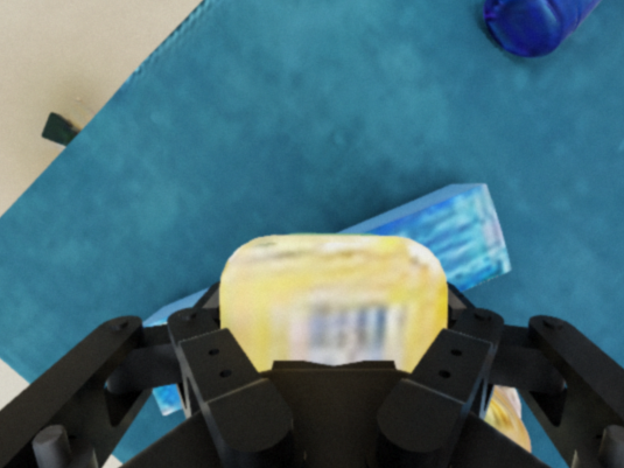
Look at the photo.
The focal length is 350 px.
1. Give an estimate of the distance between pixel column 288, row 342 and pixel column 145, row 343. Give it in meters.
I get 0.042 m.
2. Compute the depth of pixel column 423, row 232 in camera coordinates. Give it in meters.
0.189 m or so.
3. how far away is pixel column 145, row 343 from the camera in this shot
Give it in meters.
That's 0.105 m.
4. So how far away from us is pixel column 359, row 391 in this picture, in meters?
It's roughly 0.078 m from the lens.
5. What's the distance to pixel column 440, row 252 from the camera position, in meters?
I'd say 0.189 m.
